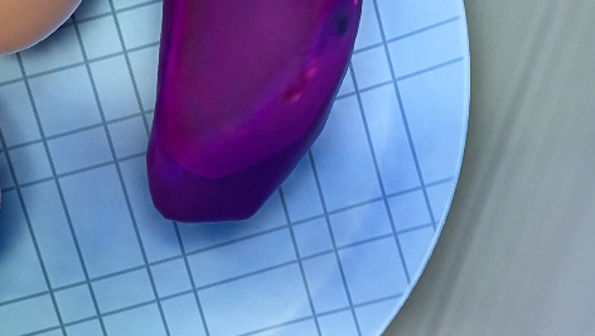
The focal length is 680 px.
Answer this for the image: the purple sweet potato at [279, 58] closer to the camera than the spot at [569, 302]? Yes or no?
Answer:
Yes
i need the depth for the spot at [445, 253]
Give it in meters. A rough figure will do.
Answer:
0.23
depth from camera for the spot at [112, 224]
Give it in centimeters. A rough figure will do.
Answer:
22
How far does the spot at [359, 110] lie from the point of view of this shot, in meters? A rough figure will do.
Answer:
0.22
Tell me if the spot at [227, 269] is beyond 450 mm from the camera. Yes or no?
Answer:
No
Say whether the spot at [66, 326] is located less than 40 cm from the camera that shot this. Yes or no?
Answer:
Yes
